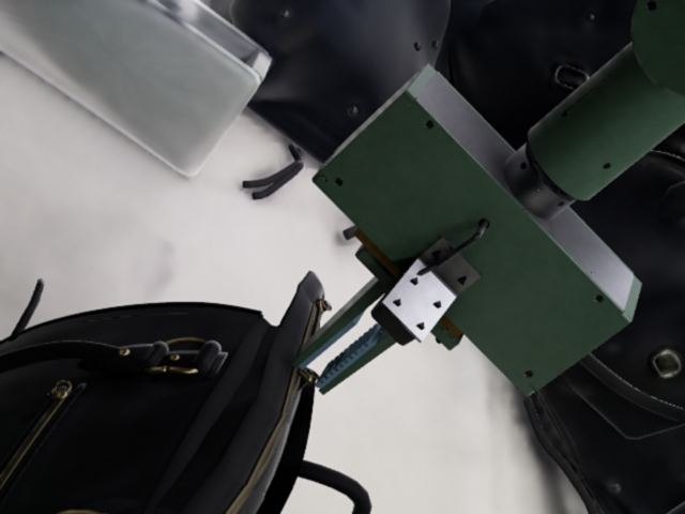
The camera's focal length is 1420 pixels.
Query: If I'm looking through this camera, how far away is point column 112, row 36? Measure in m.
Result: The camera is separated from point column 112, row 36 by 1.088 m.
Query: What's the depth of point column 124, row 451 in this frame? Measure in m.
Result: From the viewpoint of this photo, point column 124, row 451 is 0.676 m away.
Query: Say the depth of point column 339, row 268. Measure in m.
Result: In camera coordinates, point column 339, row 268 has a depth of 1.234 m.
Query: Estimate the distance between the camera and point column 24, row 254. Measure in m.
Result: The distance between the camera and point column 24, row 254 comes out to 0.974 m.
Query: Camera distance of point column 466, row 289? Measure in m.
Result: The estimated depth of point column 466, row 289 from the camera is 0.695 m.
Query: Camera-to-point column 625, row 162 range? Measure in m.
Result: Point column 625, row 162 is at a depth of 0.650 m.
